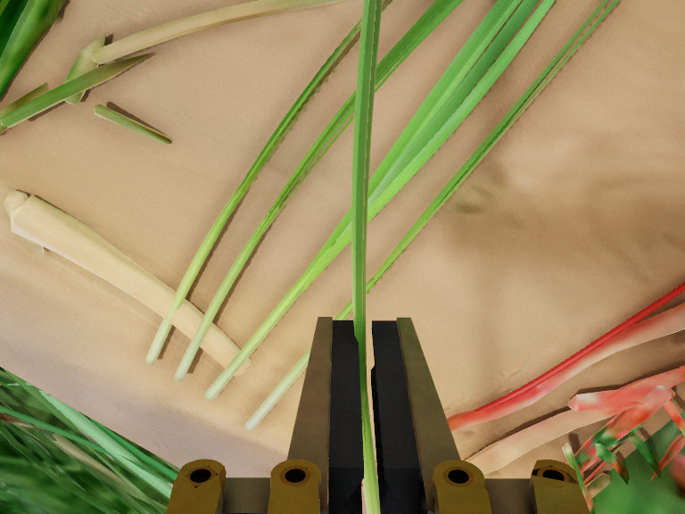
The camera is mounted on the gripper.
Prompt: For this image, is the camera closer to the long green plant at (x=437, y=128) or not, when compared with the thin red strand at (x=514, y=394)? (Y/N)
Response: Y

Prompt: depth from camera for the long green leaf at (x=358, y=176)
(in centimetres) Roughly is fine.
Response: ~17 cm

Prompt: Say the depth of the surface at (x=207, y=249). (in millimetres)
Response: ~311 mm

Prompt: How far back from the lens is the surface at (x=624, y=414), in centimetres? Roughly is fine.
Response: ~33 cm

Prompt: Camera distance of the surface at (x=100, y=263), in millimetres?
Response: ~314 mm

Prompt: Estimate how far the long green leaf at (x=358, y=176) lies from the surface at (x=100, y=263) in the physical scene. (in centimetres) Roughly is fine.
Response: ~19 cm

